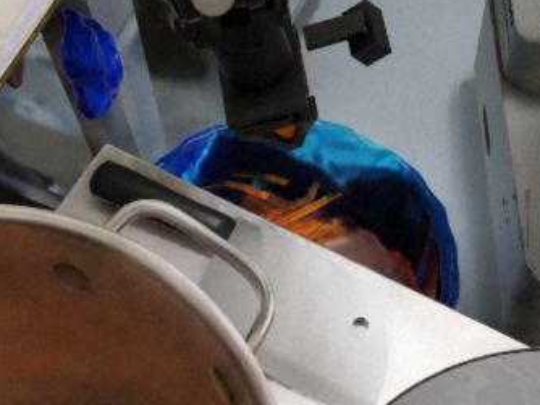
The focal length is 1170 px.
How far is the small blue plastic bag at (89, 59) from where the picture was taken in centimetres? Leave out the unit.
109.1
Which is nearest the camera out of pixel (206, 391) and pixel (518, 400)?
pixel (206, 391)
What distance is pixel (274, 344) from the camera at in centimetres? Leave out the unit.
85.1
Quick one: pixel (511, 219) nearer the lens than pixel (405, 400)? True or false?
false
Is pixel (332, 308) less than 51 centimetres out from the lens? True or false?
false
how far is pixel (405, 400) from the small blue plastic bag at (89, 59) in real life
Report lengths in centimetres. Leave out the unit.
47.7
Work out how far pixel (332, 308) is from pixel (511, 219). Report lengths in centimetres. Leave out the unit.
66.6
